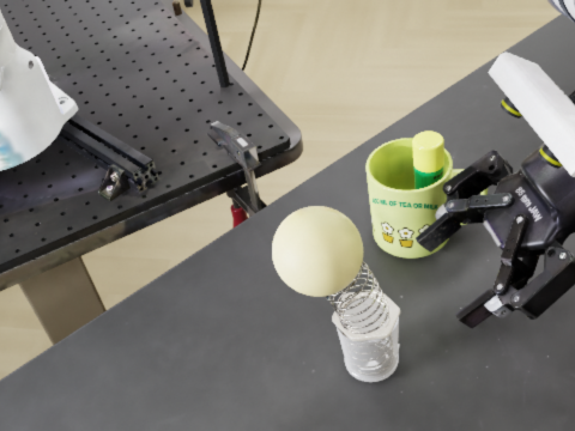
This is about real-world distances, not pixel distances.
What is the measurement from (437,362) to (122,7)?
0.834m

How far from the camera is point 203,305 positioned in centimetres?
79.6

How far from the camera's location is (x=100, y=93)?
1074mm

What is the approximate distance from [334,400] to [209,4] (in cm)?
51.9

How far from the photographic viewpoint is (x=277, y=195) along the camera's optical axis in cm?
202.5

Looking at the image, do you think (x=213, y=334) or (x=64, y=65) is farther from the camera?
(x=64, y=65)

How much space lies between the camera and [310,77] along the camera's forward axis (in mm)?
2412

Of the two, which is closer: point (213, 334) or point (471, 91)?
point (213, 334)

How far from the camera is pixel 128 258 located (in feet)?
6.345

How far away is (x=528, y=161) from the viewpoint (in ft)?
1.989

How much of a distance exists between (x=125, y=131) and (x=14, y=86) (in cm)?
16.9

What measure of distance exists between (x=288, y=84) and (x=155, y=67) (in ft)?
4.344

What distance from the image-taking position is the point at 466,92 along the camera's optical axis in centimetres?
100.0

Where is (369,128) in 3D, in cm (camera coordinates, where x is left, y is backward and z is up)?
(-23.3, -217.8, 24.7)

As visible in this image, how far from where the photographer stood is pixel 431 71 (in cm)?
234.3

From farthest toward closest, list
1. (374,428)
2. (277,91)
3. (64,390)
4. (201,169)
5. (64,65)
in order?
(277,91) > (64,65) > (201,169) > (64,390) > (374,428)

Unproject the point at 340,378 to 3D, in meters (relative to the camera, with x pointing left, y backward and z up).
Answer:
(-0.049, -0.707, -0.150)
